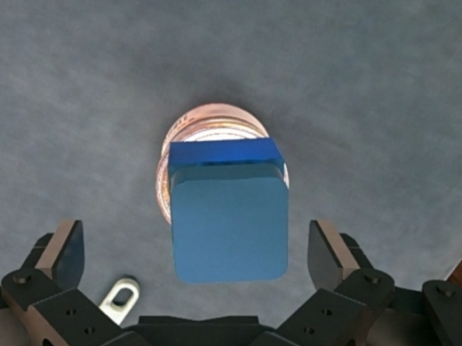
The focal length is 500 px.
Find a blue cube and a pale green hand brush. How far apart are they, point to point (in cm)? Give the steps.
Blue cube: pixel (224, 215), depth ≈ 25.2 cm
Pale green hand brush: pixel (115, 314), depth ≈ 40.2 cm
Offset across the image ≈ 13.1 cm
Depth offset = 40.2 − 25.2 = 15.0 cm
Distance = √(offset across the image² + depth offset²) = √(13.1² + 15.0²) = 19.9 cm
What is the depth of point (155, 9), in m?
0.344
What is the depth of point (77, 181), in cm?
38.0
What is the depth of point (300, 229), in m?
0.394
